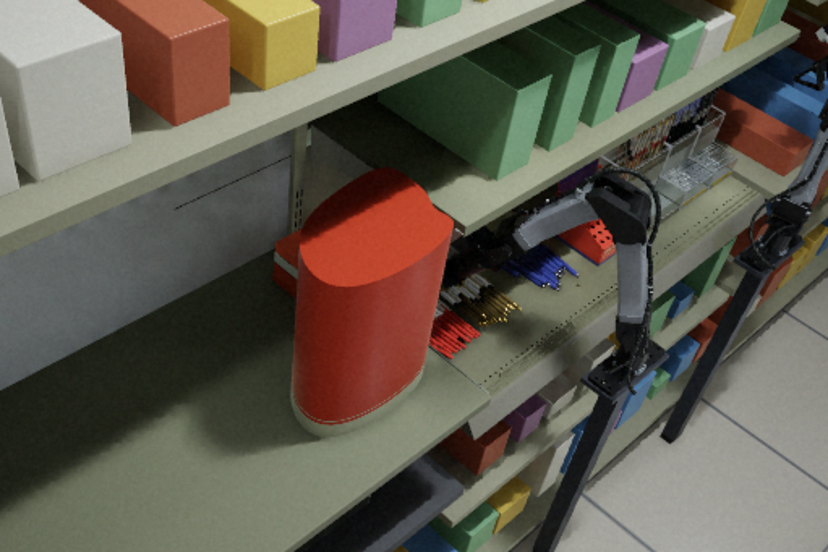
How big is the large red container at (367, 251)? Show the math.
Actual size ≈ 46.5 cm
Edge pixels: (333, 436), (389, 168)
Size in pixels = sqrt((389 - 333)^2 + (436 - 168)^2) = 274 px
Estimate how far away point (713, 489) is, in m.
2.818
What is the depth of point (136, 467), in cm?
158.9
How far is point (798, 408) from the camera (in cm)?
308.0
